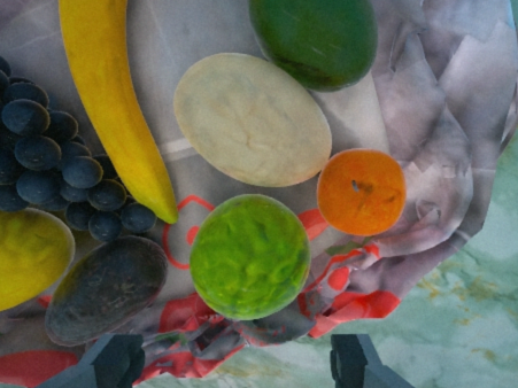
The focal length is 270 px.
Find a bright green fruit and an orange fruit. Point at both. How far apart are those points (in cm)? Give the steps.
Bright green fruit: at (263, 239), depth ≈ 13.3 cm
Orange fruit: at (360, 198), depth ≈ 14.1 cm
Offset in the image plane ≈ 5.3 cm
Depth offset = 14.1 - 13.3 = 0.8 cm
Distance = sqrt(offset in the image plane^2 + depth offset^2) = sqrt(5.3^2 + 0.8^2) = 5.4 cm
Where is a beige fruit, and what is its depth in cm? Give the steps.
Location: (267, 111)
Edges: (195, 64), (310, 178)
Apparent size = sqrt((310 - 195)^2 + (178 - 64)^2) = 162 px
Real size ≈ 7.8 cm
Distance = focal length * real size / apparent size = 270 * 7.8 / 162 = 13.0 cm
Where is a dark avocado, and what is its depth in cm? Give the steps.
Location: (108, 272)
Edges: (80, 259), (127, 321)
Apparent size = sqrt((127 - 80)^2 + (321 - 259)^2) = 78 px
Real size ≈ 4.7 cm
Distance = focal length * real size / apparent size = 270 * 4.7 / 78 = 16.3 cm
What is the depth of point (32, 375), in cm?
17.5
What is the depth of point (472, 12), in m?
0.125
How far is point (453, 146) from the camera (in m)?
0.148
